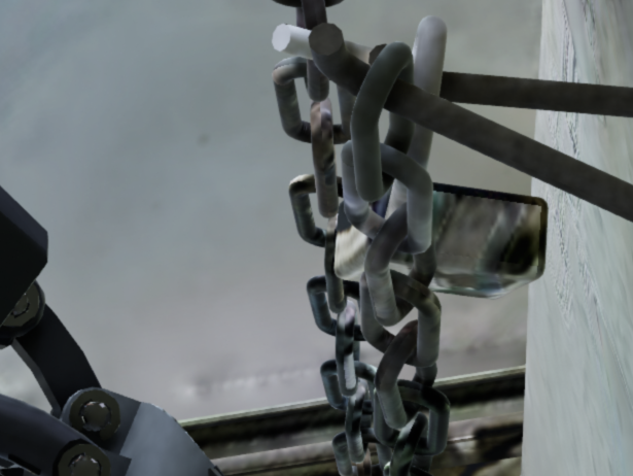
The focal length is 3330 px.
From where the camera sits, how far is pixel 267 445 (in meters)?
1.501

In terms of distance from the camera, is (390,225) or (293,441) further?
(293,441)

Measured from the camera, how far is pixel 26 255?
0.467 metres

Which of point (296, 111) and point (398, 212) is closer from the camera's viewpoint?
point (398, 212)

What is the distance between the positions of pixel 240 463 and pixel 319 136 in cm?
75.4

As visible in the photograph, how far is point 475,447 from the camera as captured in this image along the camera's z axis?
1488mm

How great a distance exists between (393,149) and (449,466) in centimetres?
89.6

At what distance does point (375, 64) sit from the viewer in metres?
0.558

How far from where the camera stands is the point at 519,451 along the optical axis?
1487mm

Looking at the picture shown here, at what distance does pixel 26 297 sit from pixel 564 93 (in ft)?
0.402

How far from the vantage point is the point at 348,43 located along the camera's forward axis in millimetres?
657

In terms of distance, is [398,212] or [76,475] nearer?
[76,475]

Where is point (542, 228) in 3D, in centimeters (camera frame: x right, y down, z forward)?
(4.9, -0.2, 72.3)

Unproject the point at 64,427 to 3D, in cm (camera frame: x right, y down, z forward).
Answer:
(-4.2, 3.1, 55.1)

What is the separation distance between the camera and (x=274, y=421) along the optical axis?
1.504 m

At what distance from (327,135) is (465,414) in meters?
0.767

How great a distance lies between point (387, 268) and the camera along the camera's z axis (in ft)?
2.117
